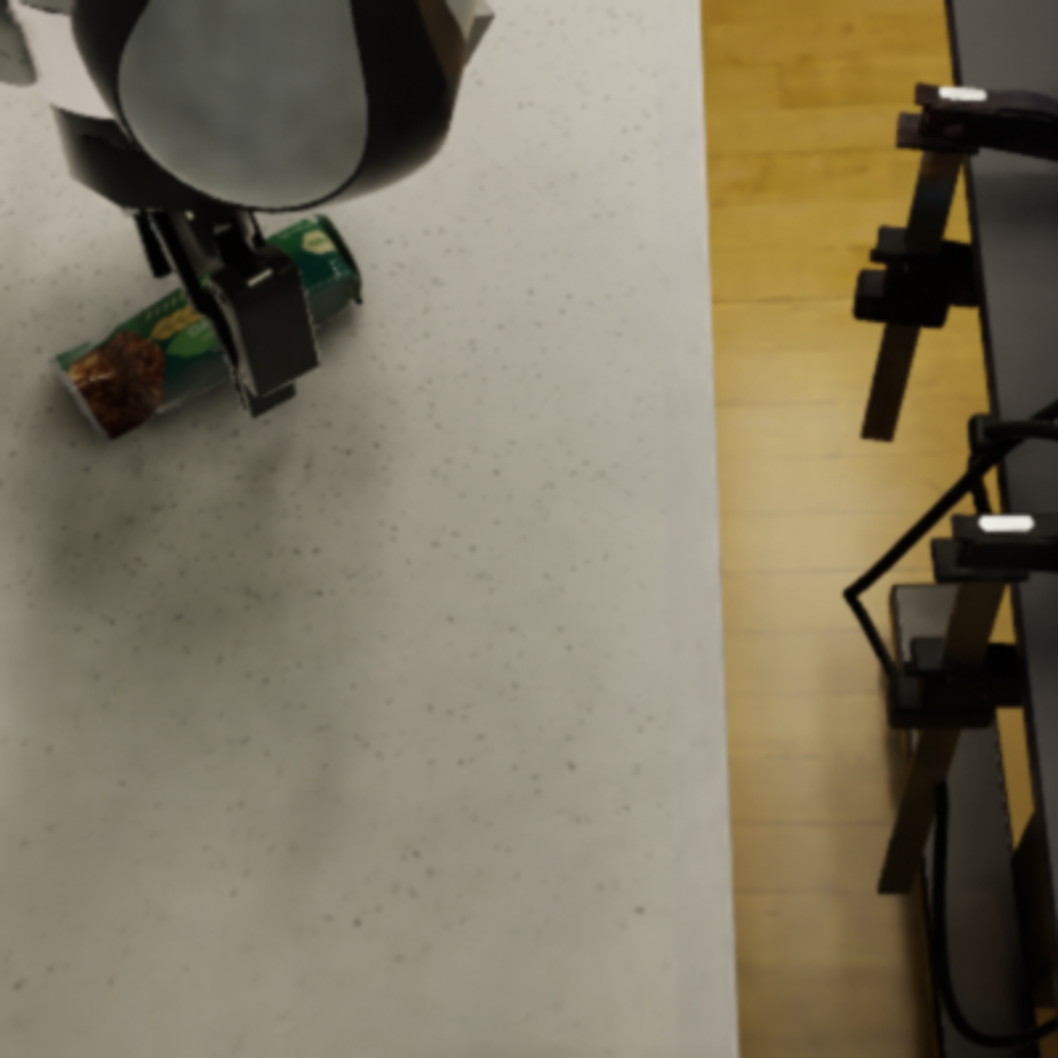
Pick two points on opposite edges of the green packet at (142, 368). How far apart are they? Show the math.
True size ≈ 4.1 cm
Endpoints: (119, 325), (166, 411)
Apparent size = sqrt((166 - 119)^2 + (411 - 325)^2) = 98 px
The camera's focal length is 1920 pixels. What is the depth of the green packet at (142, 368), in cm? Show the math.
Depth = focal length * true size / apparent size = 1920 * 4.1 / 98 = 80.3 cm
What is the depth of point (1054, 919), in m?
0.647
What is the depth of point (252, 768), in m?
0.704
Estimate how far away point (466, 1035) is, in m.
0.645
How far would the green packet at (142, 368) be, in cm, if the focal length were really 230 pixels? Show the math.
Depth = focal length * true size / apparent size = 230 * 4.1 / 98 = 9.6 cm
